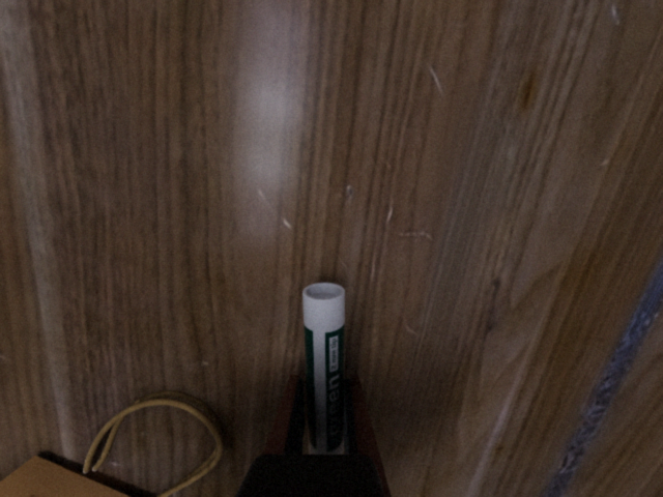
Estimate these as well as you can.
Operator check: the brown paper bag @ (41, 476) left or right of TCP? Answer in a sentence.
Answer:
To grasp the brown paper bag @ (41, 476), the jaws have to slide left.
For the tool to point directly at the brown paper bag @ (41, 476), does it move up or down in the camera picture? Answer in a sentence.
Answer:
Judging by the wrist camera, the tool tip reaches alignment with the brown paper bag @ (41, 476) by moving down.
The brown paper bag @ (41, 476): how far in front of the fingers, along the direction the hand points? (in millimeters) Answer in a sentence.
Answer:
Measured along the approach axis, the fingertips are short of the brown paper bag @ (41, 476) by 12 millimeters.
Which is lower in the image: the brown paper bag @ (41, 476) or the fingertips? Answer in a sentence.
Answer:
The brown paper bag @ (41, 476) is lower in the image.
